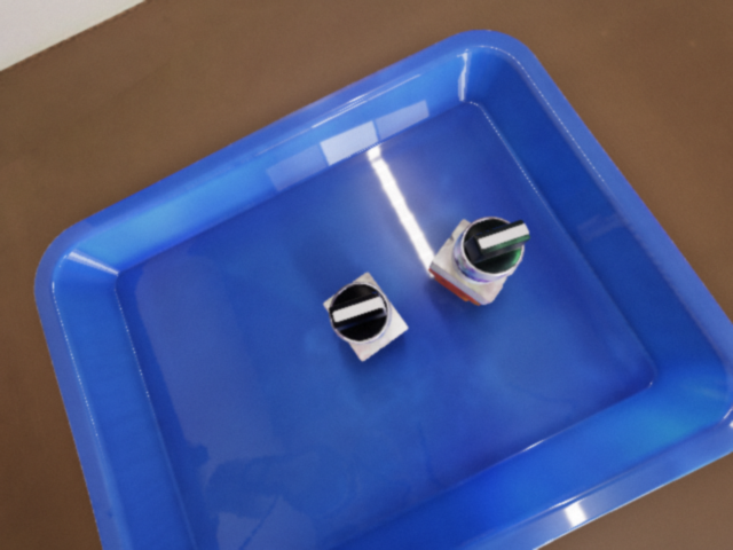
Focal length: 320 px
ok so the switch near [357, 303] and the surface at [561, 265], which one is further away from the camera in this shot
the surface at [561, 265]
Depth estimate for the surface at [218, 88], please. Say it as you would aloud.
two hundred forty-five millimetres
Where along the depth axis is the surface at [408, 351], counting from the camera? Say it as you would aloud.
one hundred ninety-five millimetres
